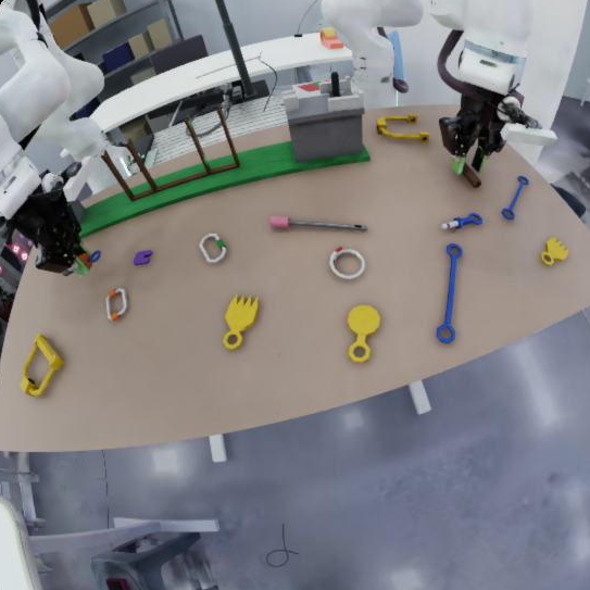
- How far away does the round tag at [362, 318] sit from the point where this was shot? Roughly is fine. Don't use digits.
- thirteen inches
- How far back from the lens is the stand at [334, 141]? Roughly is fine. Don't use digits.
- eighteen inches
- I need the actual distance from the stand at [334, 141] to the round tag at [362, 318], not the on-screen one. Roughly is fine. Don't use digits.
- twelve inches
